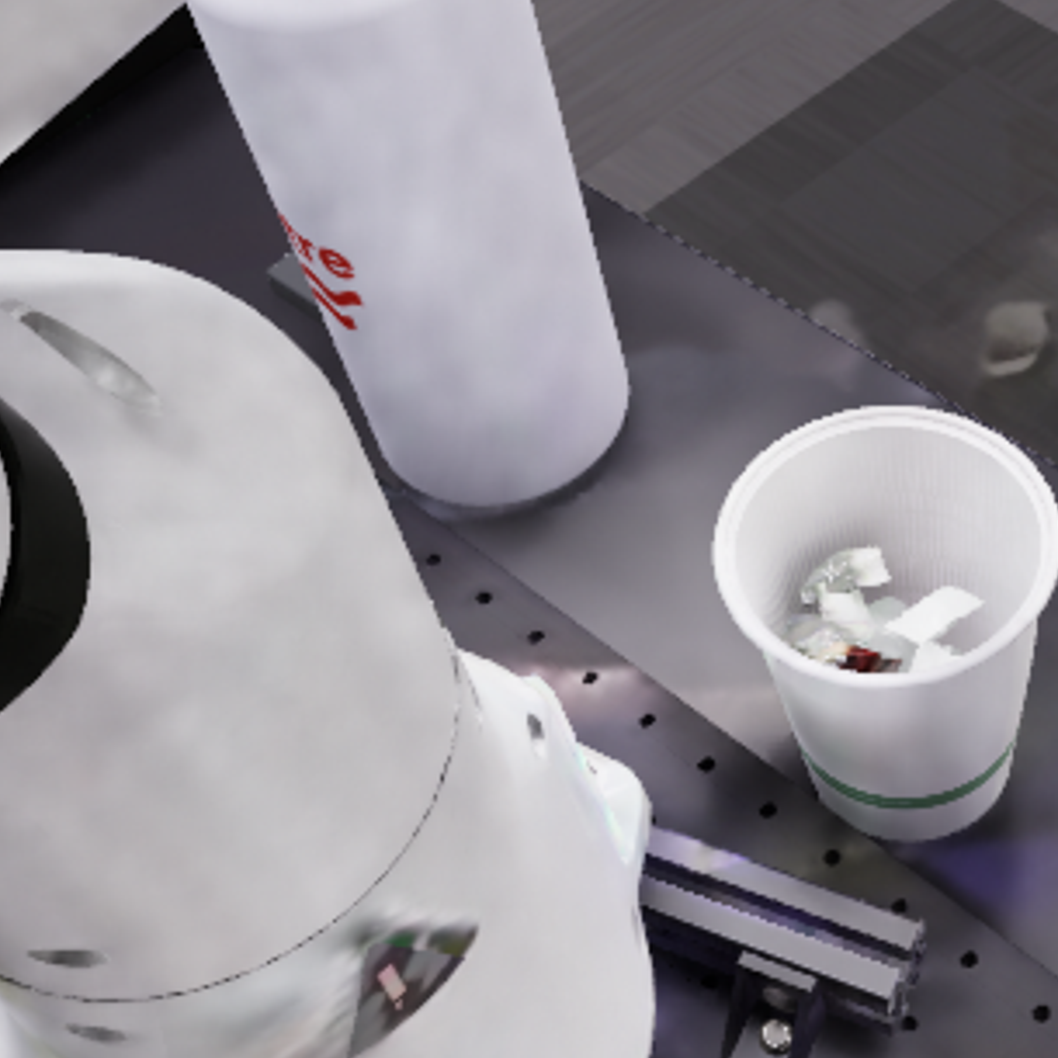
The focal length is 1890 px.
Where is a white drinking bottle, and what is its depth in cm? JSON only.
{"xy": [320, 71], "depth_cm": 49.8}
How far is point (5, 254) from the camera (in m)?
0.312
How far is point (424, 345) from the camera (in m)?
0.583
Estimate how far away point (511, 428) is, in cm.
61.9
